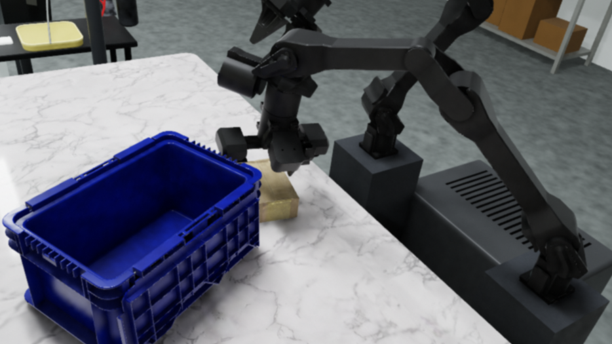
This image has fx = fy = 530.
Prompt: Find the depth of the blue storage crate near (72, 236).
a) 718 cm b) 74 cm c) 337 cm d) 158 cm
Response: b

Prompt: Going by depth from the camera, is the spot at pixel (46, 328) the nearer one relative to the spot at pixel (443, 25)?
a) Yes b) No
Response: a

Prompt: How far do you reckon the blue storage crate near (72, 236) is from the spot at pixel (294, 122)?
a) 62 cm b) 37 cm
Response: b

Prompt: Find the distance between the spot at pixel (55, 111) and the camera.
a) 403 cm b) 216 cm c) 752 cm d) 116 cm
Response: d

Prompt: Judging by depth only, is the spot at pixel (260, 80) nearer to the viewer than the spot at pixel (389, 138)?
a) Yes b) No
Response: a

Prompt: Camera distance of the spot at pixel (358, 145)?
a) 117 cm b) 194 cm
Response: a

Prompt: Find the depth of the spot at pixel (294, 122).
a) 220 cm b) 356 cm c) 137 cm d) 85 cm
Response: d

